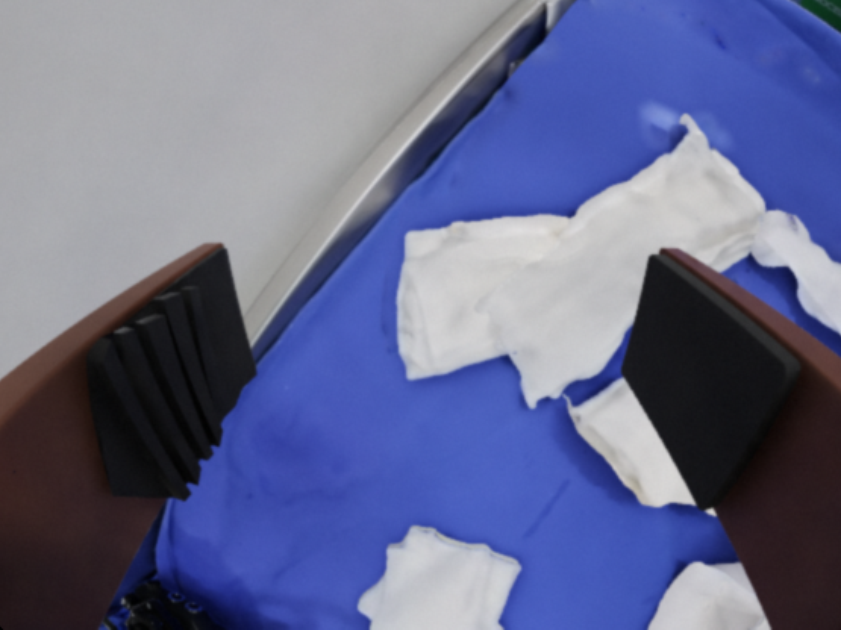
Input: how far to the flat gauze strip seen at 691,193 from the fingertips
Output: 10.2 inches
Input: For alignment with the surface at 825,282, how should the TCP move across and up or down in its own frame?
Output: 10.9 inches right / 1.6 inches down
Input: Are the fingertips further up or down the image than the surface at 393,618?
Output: up
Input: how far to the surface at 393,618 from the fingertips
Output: 10.8 inches
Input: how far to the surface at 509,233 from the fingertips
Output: 6.6 inches
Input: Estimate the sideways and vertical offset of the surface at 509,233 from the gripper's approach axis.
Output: 1.7 inches right / 1.3 inches down
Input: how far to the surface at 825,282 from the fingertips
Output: 11.7 inches
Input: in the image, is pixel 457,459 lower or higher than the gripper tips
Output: lower
